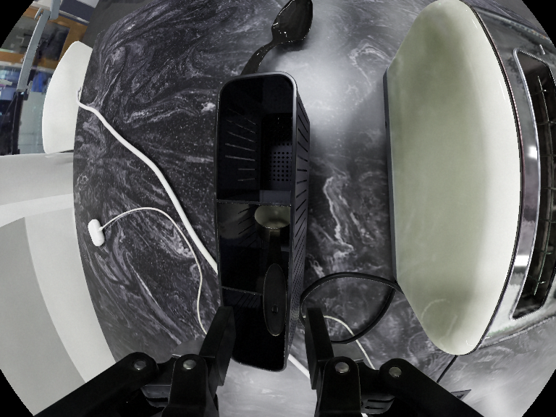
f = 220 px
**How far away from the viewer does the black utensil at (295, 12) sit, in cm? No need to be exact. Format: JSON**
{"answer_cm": 20}

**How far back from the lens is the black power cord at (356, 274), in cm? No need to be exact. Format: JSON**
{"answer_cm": 23}

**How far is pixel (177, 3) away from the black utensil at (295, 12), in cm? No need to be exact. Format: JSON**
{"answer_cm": 26}

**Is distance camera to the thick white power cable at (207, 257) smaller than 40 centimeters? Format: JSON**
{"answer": true}

